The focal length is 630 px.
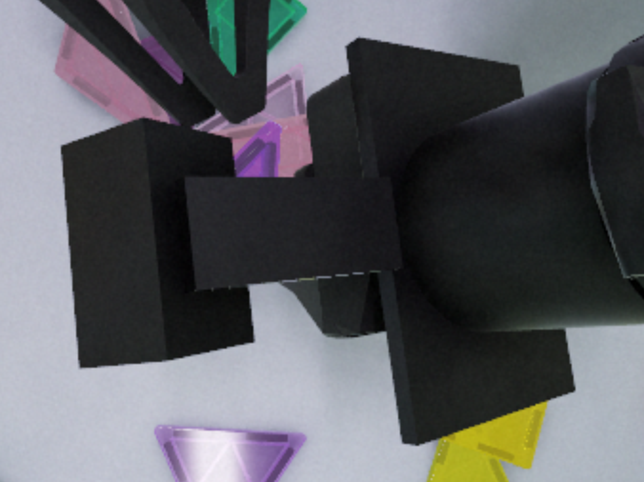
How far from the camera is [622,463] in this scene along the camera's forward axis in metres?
0.336

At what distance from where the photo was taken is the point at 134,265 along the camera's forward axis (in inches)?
4.32

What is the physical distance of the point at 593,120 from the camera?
0.102 m

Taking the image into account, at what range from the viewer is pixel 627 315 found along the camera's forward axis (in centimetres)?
12.4

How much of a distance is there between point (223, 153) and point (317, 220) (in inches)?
0.92

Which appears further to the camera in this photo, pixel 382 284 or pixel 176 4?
pixel 176 4

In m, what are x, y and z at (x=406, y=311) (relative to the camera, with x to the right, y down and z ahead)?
(0.021, 0.017, 0.153)

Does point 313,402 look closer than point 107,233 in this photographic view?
No

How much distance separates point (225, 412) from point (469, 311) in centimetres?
18.6

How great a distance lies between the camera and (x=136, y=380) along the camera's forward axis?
0.300 metres

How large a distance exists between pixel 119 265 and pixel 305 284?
0.295 ft

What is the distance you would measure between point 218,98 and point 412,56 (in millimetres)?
69

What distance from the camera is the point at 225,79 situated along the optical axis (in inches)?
8.02

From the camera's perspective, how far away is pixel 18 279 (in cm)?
29.5

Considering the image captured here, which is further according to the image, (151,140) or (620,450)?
(620,450)

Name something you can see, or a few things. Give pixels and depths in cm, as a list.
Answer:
- purple triangle tile [242,475]: 29.9 cm

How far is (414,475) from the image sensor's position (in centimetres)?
31.7

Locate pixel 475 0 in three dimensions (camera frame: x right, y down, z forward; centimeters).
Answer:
(8.7, -13.6, 34.8)
